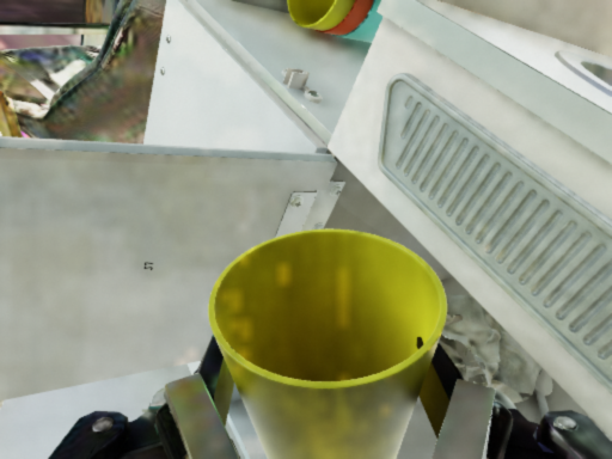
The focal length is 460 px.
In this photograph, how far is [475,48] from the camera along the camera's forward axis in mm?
181

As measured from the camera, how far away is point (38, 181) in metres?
0.193

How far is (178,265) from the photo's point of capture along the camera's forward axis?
264mm

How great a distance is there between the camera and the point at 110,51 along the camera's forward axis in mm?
1038

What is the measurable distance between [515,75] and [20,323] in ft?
0.865

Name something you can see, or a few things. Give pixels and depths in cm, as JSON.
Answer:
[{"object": "orange cup", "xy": [340, 29], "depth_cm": 43.7}]

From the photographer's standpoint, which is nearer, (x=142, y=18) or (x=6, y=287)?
(x=6, y=287)

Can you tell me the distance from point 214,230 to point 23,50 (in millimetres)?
1761

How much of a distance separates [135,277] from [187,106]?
0.197 metres

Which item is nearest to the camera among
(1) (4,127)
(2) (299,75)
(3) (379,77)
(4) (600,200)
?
(4) (600,200)

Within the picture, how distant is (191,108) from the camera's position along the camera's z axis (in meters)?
0.392

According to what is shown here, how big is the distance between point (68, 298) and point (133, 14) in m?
0.934

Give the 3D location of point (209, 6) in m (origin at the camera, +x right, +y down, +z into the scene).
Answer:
(-0.083, -0.192, 0.392)

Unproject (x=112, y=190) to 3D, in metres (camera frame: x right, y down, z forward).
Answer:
(-0.090, -0.018, 0.212)

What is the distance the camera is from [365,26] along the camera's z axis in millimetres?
443

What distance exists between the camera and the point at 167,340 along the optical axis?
30.8 centimetres

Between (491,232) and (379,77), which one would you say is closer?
(491,232)

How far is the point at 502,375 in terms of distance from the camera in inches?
15.23
